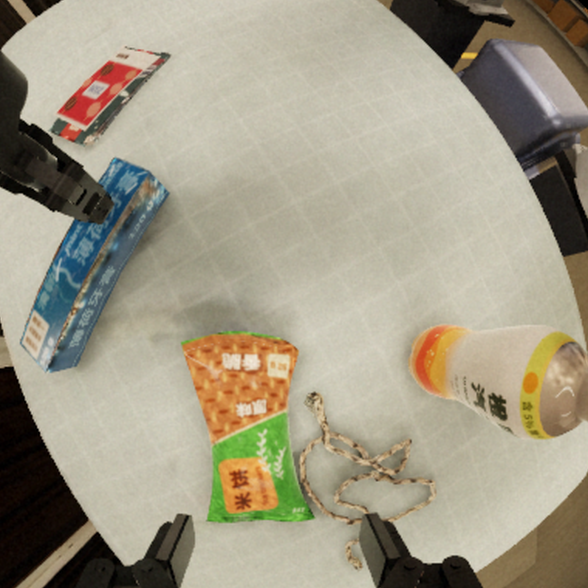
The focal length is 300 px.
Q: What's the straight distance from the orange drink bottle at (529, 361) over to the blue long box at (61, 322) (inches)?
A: 13.3 in.
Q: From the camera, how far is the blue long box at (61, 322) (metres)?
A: 0.208 m.
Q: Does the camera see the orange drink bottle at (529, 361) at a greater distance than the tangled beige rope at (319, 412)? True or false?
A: False.
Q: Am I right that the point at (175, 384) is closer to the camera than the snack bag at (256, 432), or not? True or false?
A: False.
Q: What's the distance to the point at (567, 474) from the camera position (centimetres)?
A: 26.9 cm.
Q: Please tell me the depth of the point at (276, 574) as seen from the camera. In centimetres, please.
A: 24.0 cm.
